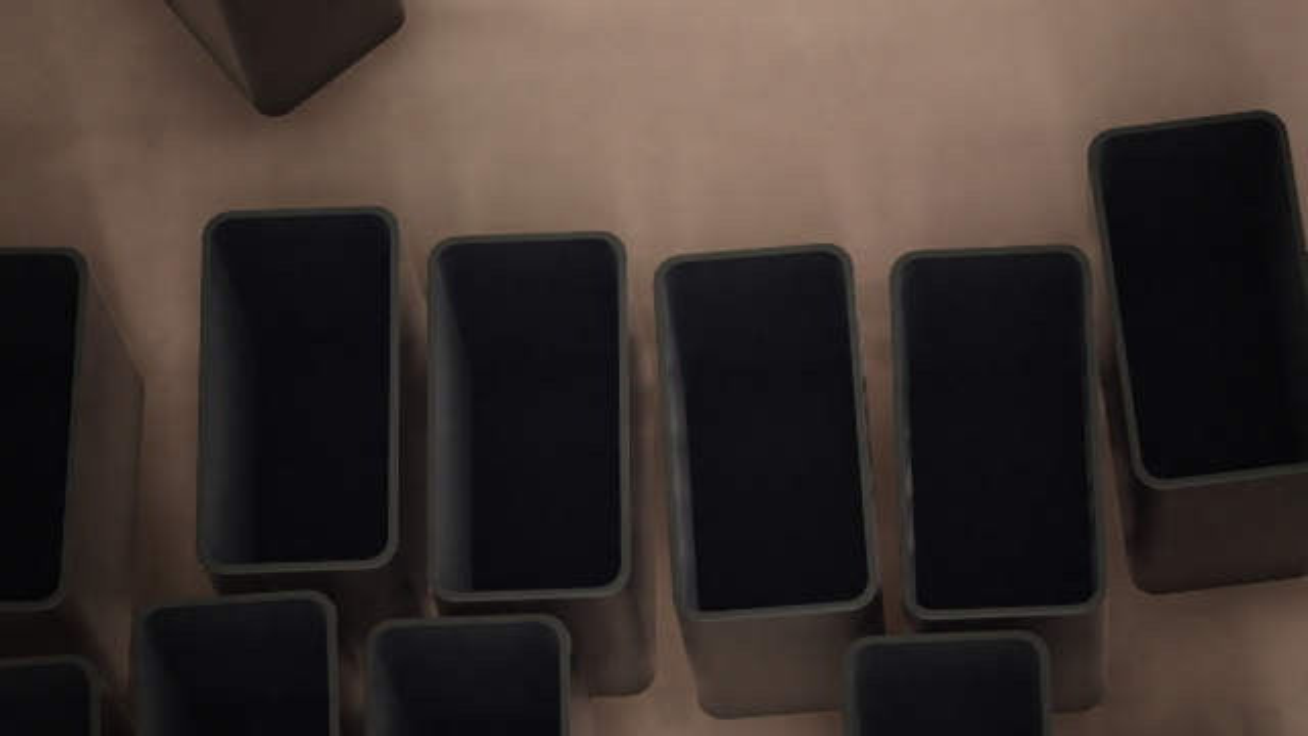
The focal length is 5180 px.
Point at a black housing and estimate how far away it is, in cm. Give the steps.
Pixel: (959, 393)
Opposite edges: (897, 484), (1101, 477)
Apparent span = √((1101 - 897)² + (484 - 477)²) = 204 px
Real span ≈ 2.8 cm
Depth = focal length × real span / apparent span = 5180 × 2.8 / 204 = 71.1 cm
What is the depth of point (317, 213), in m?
0.743
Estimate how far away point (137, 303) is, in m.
0.795
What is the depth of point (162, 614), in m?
0.727
